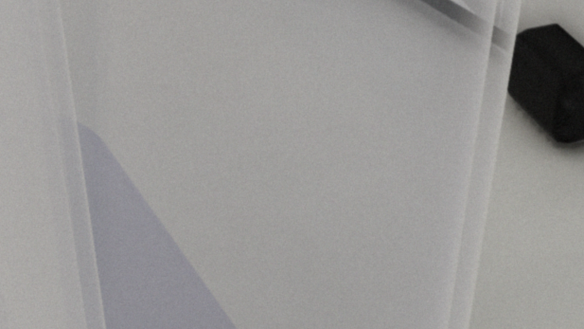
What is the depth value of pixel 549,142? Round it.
51 centimetres

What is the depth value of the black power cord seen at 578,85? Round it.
49 centimetres

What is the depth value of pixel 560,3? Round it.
52 centimetres

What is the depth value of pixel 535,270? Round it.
46 centimetres

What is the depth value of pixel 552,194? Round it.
49 centimetres

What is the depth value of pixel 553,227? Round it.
47 centimetres

